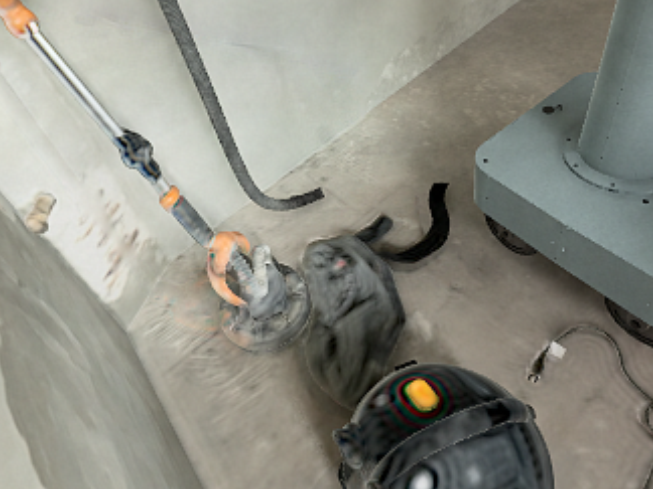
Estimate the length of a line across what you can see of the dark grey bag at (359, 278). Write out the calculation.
Actual span ≈ 30.5 cm
Opposite edges: (304, 253), (400, 297)
Span in the image = √((400 - 304)² + (297 - 253)²) = 106 px
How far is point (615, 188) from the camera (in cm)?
111.3
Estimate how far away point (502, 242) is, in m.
1.47
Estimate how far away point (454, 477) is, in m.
0.72
